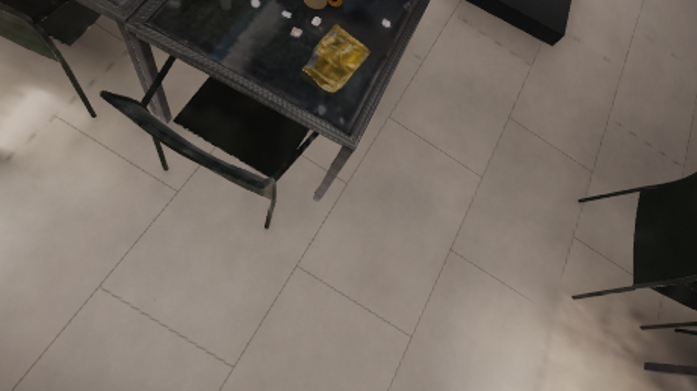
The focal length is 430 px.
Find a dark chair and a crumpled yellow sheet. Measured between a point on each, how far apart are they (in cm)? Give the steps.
Dark chair: at (262, 145), depth: about 158.8 cm
Crumpled yellow sheet: at (342, 58), depth: about 148.7 cm
Offset across the image: about 42.9 cm
Depth offset = 158.8 - 148.7 = 10.1 cm
Straight-line distance = sqrt(offset across the image^2 + depth offset^2) = sqrt(42.9^2 + 10.1^2) = 44.1 cm
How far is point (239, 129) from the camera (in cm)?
158.7
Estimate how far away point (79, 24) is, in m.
1.561
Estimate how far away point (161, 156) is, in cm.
170.0
